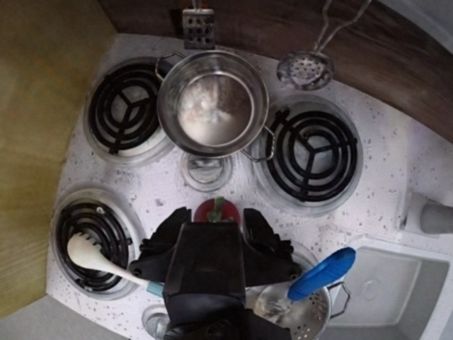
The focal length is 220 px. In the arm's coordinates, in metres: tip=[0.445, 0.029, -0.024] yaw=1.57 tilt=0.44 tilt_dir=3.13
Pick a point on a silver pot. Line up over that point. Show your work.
Silver pot: at (238, 103)
Where the gripper would land: (217, 216)
Offset right in the image: about 0.020 m
Offset up in the image: about 0.108 m
Image right, in the arm's axes = (cos(yaw), sin(yaw)) = (cos(1.57), sin(1.57)) = (0.001, 1.000)
Image up, in the arm's axes = (-sin(yaw), cos(yaw)) = (-1.000, 0.001)
Move = offset right * image right + offset up * image up = 0.020 * (0.001, 1.000) + 0.108 * (-1.000, 0.001) = (-0.108, 0.020) m
Goal = tip + move = (0.445, 0.029) + (-0.108, 0.020) = (0.337, 0.049) m
Length of the move = sqrt((-0.108)^2 + 0.020^2) = 0.110 m
Lined up before moving (within 0.02 m)? 0.110 >= 0.02, so no
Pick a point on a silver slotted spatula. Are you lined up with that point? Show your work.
Silver slotted spatula: at (202, 35)
Where the gripper would land: (217, 216)
Offset right in the image: about -0.012 m
Offset up in the image: about 0.148 m
Image right, in the arm's axes = (cos(yaw), sin(yaw)) = (cos(1.57), sin(1.57)) = (0.001, 1.000)
Image up, in the arm's axes = (-sin(yaw), cos(yaw)) = (-1.000, 0.001)
Move = offset right * image right + offset up * image up = -0.012 * (0.001, 1.000) + 0.148 * (-1.000, 0.001) = (-0.148, -0.012) m
Goal = tip + move = (0.445, 0.029) + (-0.148, -0.012) = (0.297, 0.017) m
Length of the move = sqrt((-0.148)^2 + (-0.012)^2) = 0.148 m
Lined up (within 0.02 m)? 0.148 >= 0.02, so no
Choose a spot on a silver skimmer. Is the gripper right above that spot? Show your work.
Silver skimmer: at (289, 77)
Where the gripper would land: (217, 216)
Offset right in the image: about 0.061 m
Offset up in the image: about 0.114 m
Image right, in the arm's axes = (cos(yaw), sin(yaw)) = (cos(1.57), sin(1.57)) = (0.001, 1.000)
Image up, in the arm's axes = (-sin(yaw), cos(yaw)) = (-1.000, 0.001)
Move = offset right * image right + offset up * image up = 0.061 * (0.001, 1.000) + 0.114 * (-1.000, 0.001) = (-0.114, 0.061) m
Goal = tip + move = (0.445, 0.029) + (-0.114, 0.061) = (0.331, 0.090) m
Length of the move = sqrt((-0.114)^2 + 0.061^2) = 0.129 m
Lined up (within 0.02 m)? 0.129 >= 0.02, so no
